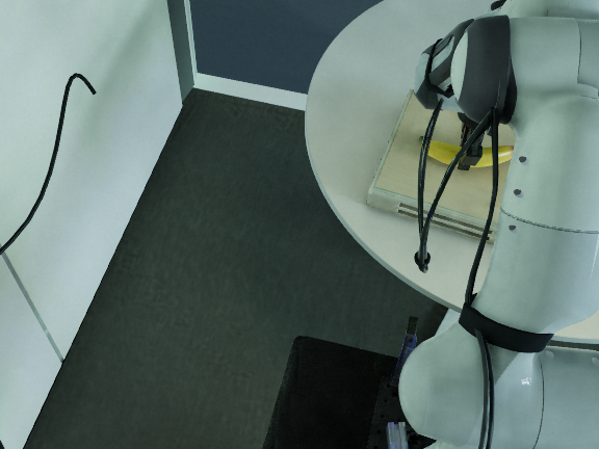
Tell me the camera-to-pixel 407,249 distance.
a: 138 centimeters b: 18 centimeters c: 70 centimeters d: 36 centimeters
a

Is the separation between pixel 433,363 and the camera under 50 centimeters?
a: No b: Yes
a

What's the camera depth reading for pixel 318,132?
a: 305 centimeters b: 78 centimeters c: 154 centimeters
c

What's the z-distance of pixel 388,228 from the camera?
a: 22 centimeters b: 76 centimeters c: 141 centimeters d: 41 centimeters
c

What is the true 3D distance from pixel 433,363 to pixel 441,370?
1 centimeter.

